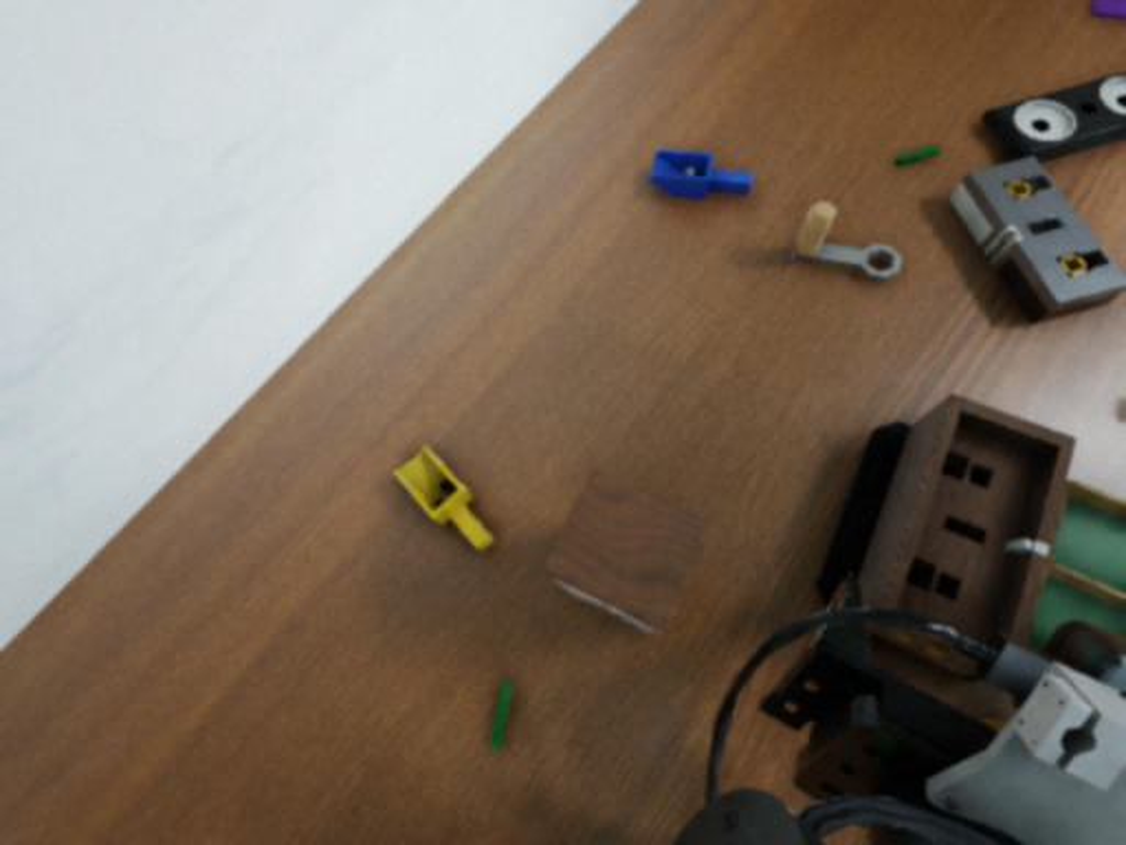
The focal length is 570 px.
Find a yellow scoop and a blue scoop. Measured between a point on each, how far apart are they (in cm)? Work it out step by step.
Yellow scoop: at (412, 474), depth ≈ 39.0 cm
Blue scoop: at (669, 170), depth ≈ 46.6 cm
Difference in the image plane ≈ 31.0 cm
Depth difference = 46.6 - 39.0 = 7.6 cm
Straight-line distance = √(difference in the image plane² + depth difference²) = √(31.0² + 7.6²) = 31.9 cm
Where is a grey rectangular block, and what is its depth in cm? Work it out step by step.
Position in the image: (1025, 251)
Opposite edges: (991, 167), (1084, 310)
Span in pixels = √((1084 - 991)² + (310 - 167)²) = 171 px
Physical span ≈ 12.0 cm
Distance = focal length × physical span / span in pixels = 570 × 12.0 / 171 = 40.0 cm
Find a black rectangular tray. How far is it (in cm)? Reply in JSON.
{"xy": [1072, 130], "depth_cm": 42.7}
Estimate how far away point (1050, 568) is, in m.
0.31
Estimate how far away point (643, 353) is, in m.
0.42
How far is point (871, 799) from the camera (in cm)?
16.9
